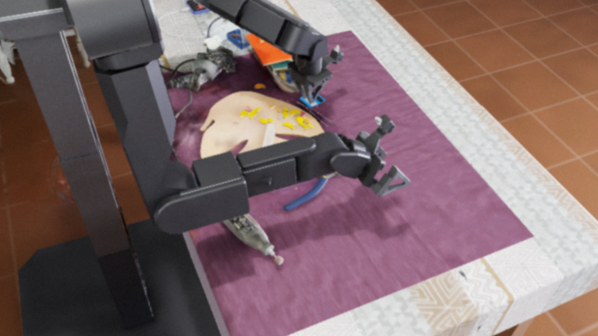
| the patterned rag located at [206, 69] camera depth (metres) | 1.59 |
| the blue handled pliers located at [300, 201] camera distance (metres) | 1.29 |
| the surface at [497, 335] distance from lens (metres) | 1.60 |
| closest to lens, the surface at [89, 307] or the surface at [521, 182] | surface at [521, 182] |
| camera-to-surface at [185, 147] distance (metres) | 1.42 |
| the surface at [518, 74] or the surface at [399, 102] farther away | surface at [518, 74] |
| depth to the surface at [26, 311] (metres) | 1.64 |
| the patterned rag located at [206, 69] distance from the blue handled pliers located at [300, 201] (metres) | 0.53 |
